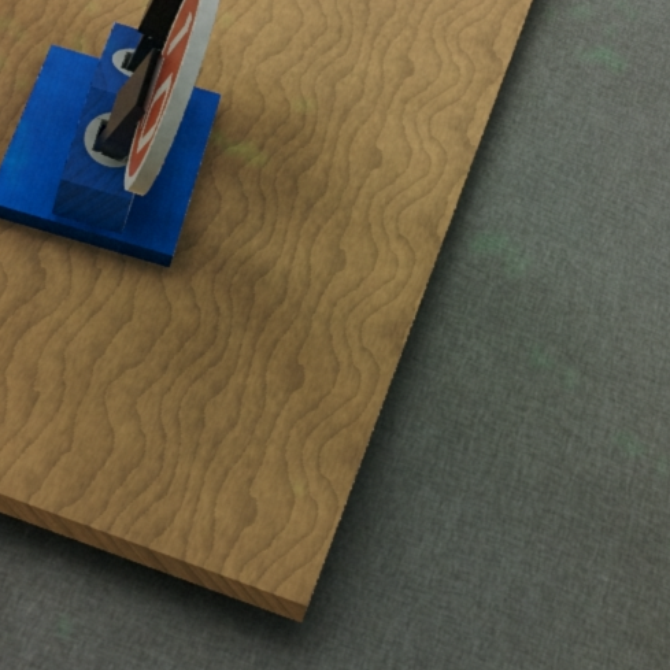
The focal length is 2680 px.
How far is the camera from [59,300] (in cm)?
74.7

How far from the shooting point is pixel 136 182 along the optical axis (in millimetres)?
686

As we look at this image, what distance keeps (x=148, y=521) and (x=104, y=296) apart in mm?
94

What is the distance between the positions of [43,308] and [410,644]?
0.140m

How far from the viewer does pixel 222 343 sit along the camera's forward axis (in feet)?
2.467

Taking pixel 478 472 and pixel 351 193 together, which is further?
pixel 351 193

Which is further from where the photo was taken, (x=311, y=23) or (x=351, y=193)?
(x=311, y=23)

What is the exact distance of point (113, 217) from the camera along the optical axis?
30.23 inches

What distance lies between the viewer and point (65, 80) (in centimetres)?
83.0

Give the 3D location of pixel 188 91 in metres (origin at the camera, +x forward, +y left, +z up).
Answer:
(0.667, 0.037, 0.061)

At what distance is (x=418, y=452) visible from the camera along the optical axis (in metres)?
0.764

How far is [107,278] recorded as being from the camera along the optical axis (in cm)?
76.2

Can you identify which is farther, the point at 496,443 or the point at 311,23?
the point at 311,23

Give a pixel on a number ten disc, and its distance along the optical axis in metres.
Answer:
[191,17], 0.683 metres

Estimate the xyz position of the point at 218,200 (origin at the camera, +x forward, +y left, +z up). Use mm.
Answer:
(809, 35, 41)

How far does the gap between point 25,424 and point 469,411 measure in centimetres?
14.5

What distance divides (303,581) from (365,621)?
1.21 inches

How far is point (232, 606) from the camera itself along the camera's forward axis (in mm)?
690
